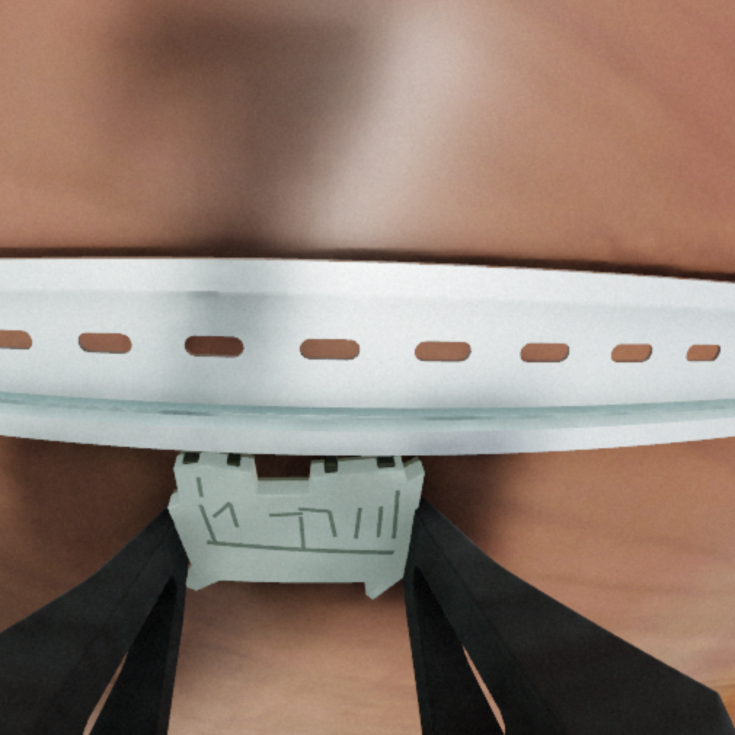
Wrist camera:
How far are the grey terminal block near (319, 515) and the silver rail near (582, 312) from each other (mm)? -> That's roughly 61 mm.
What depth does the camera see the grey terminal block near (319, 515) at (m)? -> It's about 0.102 m away.
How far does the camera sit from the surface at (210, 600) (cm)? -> It's roughly 12.4 cm from the lens.
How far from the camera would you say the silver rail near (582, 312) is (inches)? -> 3.8 in.
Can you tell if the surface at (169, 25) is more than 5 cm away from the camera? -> Yes
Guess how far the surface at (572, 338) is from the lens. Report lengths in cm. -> Estimated at 9.9 cm.
